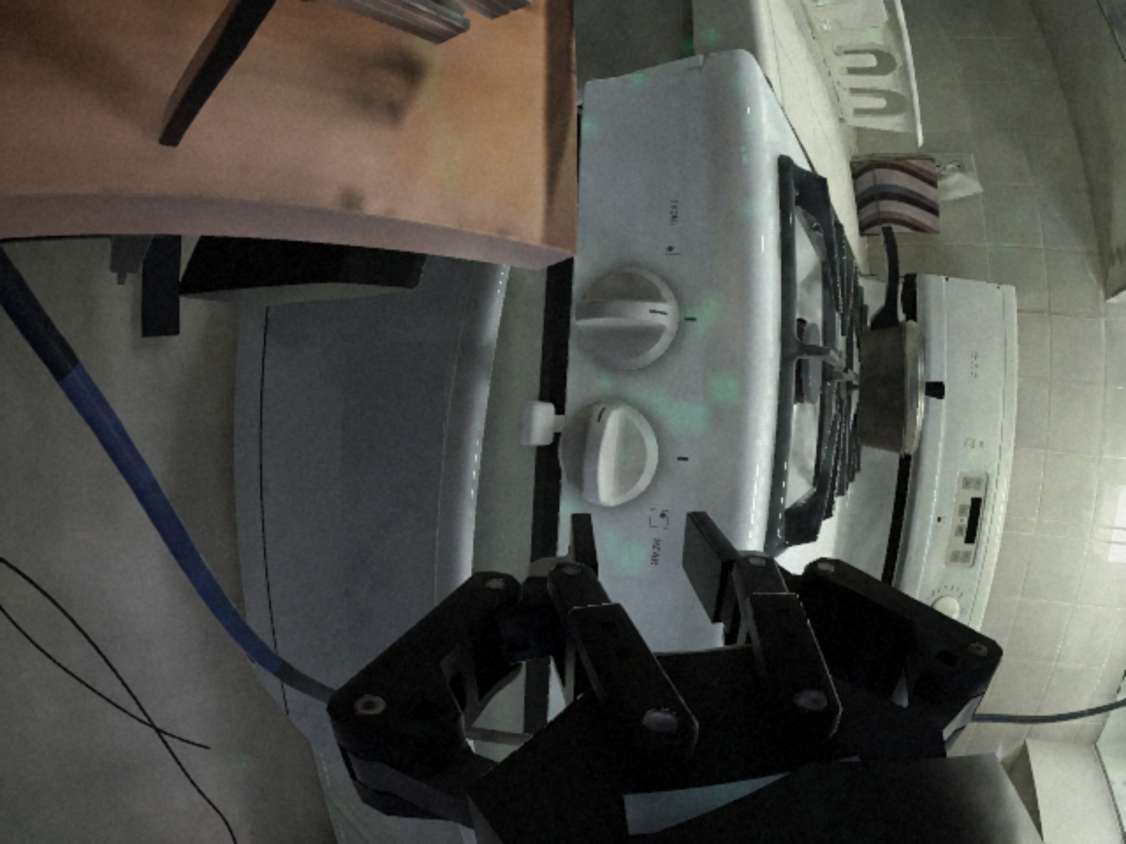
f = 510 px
2 cm wide hole, the stove knob seen at 600,433 pass or not -> no
Compare the depth of the metal pot seen at 885,398 and the grey panel seen at 248,401. Which is farther? -> the grey panel
Which is further into the scene, the stove knob seen at 600,433 or the striped tissue box seen at 903,185? -> the striped tissue box
Give the depth of the burner grate seen at 806,192 relative to the camera. -> 27.8 cm
